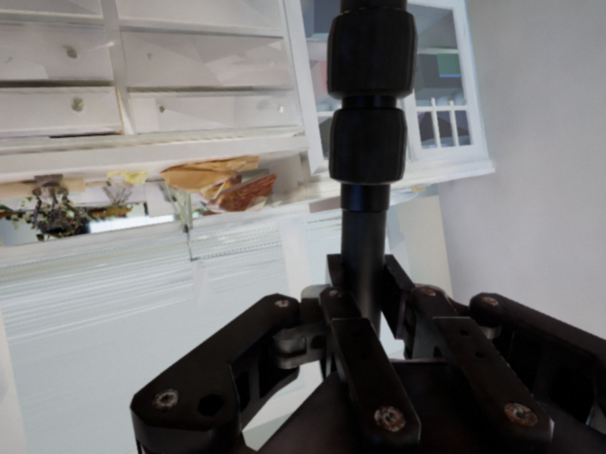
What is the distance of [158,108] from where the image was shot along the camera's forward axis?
4.241 ft

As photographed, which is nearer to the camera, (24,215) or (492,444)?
(492,444)

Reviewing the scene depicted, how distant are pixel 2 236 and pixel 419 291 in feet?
6.084

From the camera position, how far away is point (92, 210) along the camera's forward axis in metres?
1.626

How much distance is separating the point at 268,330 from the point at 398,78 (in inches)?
3.79

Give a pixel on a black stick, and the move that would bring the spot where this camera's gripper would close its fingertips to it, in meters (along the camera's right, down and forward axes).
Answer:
(360,46), offset (-0.005, -0.084, -0.045)

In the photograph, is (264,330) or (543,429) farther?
(264,330)

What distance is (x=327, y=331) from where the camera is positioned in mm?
107

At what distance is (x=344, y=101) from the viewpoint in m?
0.143

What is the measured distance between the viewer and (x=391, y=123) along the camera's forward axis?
0.135m

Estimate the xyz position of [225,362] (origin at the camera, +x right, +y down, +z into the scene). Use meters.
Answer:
(-0.019, 0.034, 0.091)

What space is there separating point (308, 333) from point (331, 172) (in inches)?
2.54

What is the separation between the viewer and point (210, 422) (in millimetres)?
74

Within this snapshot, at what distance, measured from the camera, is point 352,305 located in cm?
11.8

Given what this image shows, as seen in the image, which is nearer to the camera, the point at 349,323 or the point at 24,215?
the point at 349,323

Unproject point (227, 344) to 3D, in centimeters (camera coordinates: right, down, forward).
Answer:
(-2.0, 3.1, 9.8)

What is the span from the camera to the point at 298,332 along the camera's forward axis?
0.118m

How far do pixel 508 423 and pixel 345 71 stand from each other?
11.4cm
